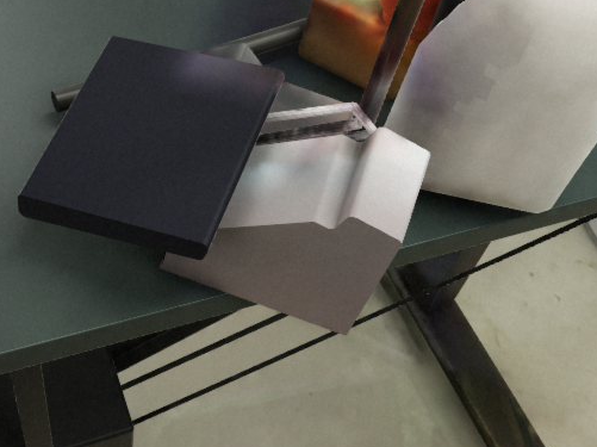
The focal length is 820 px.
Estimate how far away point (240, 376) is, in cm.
72.9
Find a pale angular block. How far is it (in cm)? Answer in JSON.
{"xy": [302, 246], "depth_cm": 33.9}
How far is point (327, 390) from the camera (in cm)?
125.1
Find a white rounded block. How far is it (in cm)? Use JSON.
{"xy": [536, 107], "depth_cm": 36.6}
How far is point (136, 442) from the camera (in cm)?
115.8
